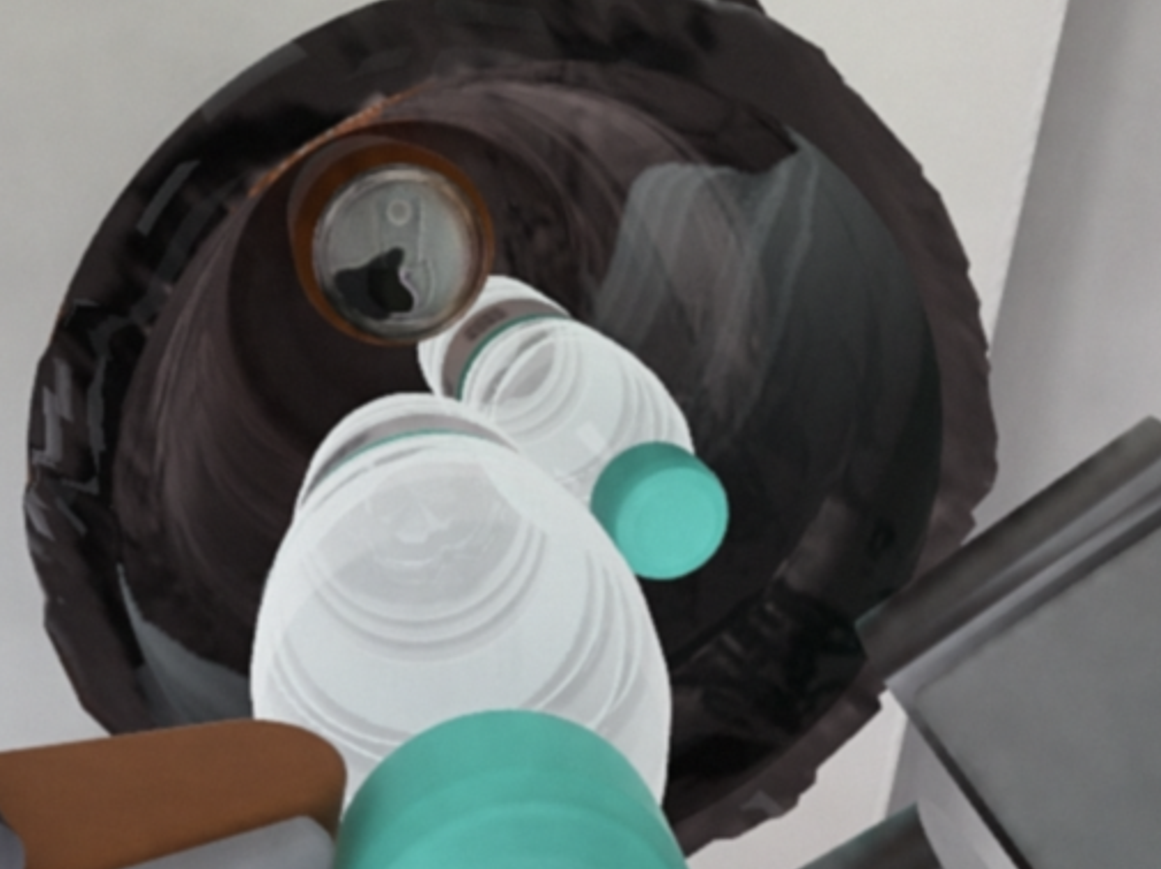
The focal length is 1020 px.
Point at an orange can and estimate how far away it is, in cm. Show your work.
Location: (352, 233)
Edge pixels: (390, 137), (390, 344)
Size in pixels = 344 - 137 = 207 px
Real size ≈ 6.6 cm
Depth = focal length * real size / size in pixels = 1020 * 6.6 / 207 = 32.5 cm
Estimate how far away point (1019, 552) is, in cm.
8.0
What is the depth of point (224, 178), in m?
0.175
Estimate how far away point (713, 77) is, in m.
0.189
